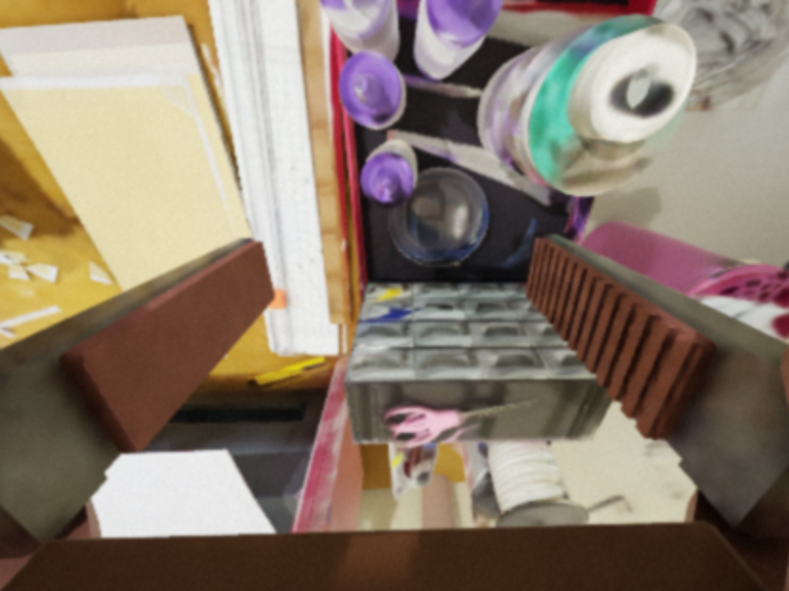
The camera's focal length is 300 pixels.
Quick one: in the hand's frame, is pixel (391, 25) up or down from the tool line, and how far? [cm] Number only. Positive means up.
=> +9.5
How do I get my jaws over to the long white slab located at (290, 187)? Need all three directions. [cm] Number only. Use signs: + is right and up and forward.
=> -11.0, +0.1, +20.9
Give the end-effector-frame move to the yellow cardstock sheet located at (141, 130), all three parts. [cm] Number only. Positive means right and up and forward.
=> -22.8, +4.9, +20.2
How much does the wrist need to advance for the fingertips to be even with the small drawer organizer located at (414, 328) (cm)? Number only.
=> 12.9
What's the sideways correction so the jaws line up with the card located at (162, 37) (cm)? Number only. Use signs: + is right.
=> -18.5
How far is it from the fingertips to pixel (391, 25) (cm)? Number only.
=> 14.7
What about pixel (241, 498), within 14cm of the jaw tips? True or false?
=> false
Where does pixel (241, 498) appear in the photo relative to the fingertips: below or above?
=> below
